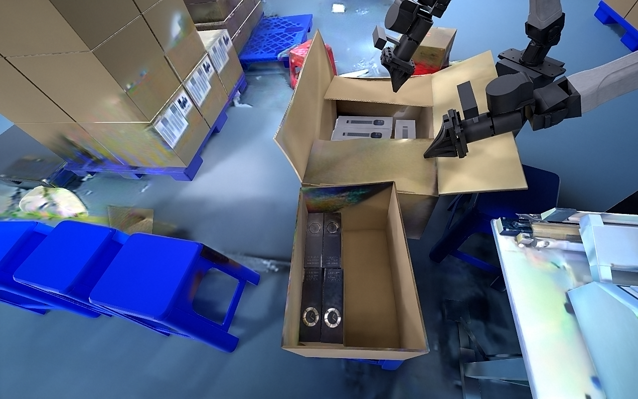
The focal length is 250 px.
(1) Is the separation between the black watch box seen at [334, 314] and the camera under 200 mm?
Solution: No
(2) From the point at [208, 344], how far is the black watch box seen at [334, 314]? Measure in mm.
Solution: 717 mm
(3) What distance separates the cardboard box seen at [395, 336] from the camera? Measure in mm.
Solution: 595 mm
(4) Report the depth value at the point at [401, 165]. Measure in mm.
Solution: 670 mm
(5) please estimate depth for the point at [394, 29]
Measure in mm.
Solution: 641 mm
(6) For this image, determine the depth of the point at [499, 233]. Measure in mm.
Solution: 514 mm
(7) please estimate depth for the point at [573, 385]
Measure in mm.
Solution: 370 mm
